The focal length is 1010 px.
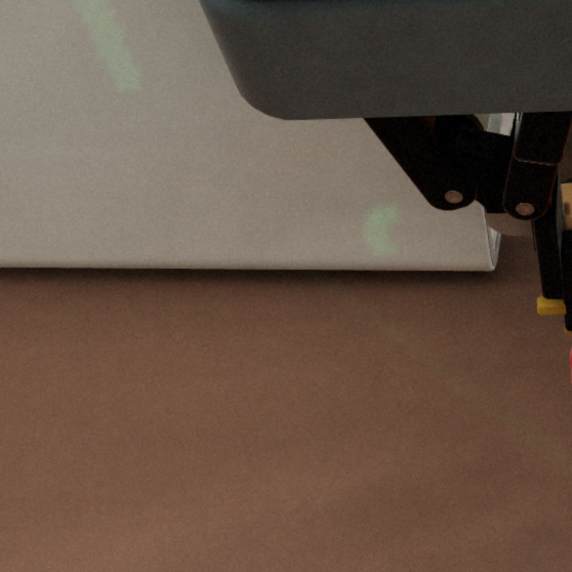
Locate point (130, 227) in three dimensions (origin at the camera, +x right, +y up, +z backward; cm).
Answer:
(-6.5, 2.5, -41.7)

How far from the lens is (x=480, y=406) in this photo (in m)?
0.35

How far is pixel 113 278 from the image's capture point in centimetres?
44.6

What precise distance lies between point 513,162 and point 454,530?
12.2cm

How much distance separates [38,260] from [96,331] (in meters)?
0.05

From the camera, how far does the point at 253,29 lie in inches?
5.49

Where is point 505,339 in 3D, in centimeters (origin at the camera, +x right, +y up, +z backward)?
(8.0, -1.9, -36.8)

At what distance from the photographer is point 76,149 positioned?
0.39 m

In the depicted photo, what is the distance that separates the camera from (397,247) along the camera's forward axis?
1.273ft

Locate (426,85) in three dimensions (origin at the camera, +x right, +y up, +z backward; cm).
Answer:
(2.0, 2.9, -14.3)

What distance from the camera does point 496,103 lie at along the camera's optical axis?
0.471ft

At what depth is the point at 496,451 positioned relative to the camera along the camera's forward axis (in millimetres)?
335

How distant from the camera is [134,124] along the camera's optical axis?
376 mm

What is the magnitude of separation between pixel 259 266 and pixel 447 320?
8.2cm

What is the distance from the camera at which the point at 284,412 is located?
36.7 centimetres

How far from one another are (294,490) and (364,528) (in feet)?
0.09

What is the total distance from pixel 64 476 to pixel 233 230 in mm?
114

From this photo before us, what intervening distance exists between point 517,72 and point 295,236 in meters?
0.26
